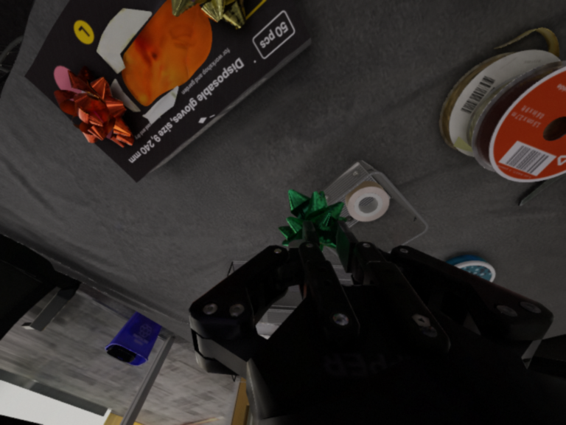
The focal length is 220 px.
**Question:** When you look at this picture and think about how far things are from the camera, which would you say is nearer, the blue bin at [144, 336] or the red bow at [85, 107]?
**Answer:** red bow

**Question:** From the camera, how far is the tape roll at [376, 209]? (Unit: inches)
**Answer:** 11.4

**Question:** What distance separates the surface at [158, 173] from the tape roll at [376, 209]? (Unit: inches)
**Answer:** 12.3

**Question:** What distance separates the blue bin at [144, 336] from the surface at [423, 4]? (Unit: inches)
**Answer:** 81.8

